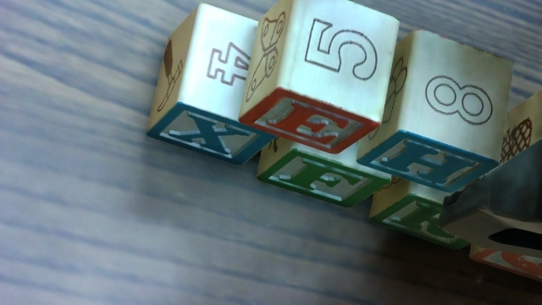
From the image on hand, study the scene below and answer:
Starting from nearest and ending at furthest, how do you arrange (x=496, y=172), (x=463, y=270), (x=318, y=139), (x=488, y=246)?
(x=496, y=172) → (x=488, y=246) → (x=318, y=139) → (x=463, y=270)

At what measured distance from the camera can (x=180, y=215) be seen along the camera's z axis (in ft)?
1.704

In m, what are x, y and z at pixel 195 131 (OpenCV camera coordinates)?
(-0.021, -0.006, 0.513)

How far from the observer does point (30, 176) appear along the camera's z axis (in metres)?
0.507

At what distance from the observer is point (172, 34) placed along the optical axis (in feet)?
1.728

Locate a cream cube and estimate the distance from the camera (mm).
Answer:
(328, 73), 479 mm

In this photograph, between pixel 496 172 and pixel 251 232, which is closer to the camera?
pixel 496 172

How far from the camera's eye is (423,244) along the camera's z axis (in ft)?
1.786

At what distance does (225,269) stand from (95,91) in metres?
0.061

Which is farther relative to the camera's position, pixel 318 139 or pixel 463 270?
pixel 463 270

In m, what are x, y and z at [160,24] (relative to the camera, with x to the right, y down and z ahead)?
(-0.031, -0.036, 0.534)

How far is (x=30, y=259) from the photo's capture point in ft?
1.640

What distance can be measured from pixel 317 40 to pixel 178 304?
0.085 meters

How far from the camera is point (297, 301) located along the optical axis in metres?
0.525

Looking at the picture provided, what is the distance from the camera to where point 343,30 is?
19.07 inches

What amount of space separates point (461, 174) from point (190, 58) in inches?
3.11

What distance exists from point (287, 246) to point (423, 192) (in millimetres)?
42

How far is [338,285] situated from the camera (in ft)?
1.741
